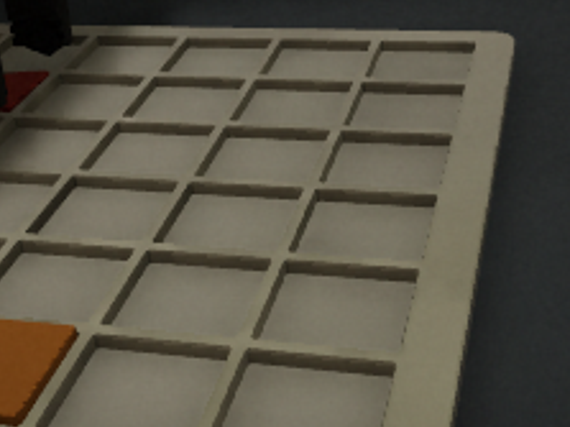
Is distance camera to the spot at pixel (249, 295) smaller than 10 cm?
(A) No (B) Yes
A
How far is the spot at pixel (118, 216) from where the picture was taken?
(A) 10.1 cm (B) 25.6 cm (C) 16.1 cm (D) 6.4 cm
B
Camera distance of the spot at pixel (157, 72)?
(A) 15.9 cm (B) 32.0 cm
B
